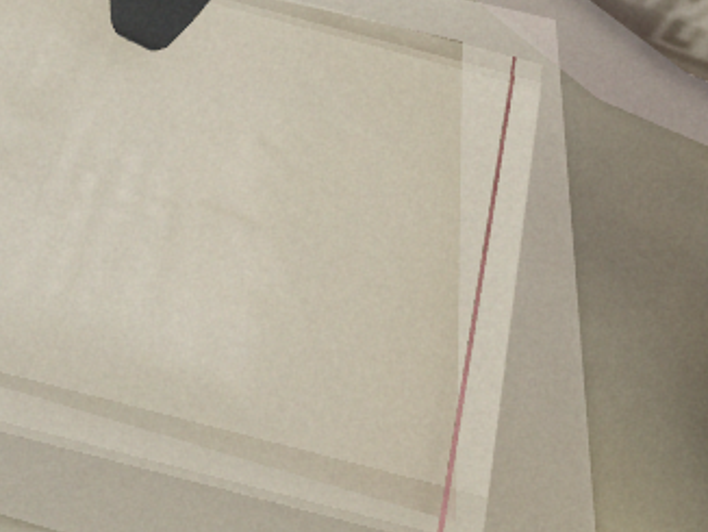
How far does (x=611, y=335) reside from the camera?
338 mm

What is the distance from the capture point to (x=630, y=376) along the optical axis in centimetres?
32.9

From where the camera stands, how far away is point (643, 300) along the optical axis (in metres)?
0.349

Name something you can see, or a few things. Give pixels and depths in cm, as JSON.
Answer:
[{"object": "flat bag", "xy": [185, 476], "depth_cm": 27.4}]

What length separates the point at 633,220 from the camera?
0.371m
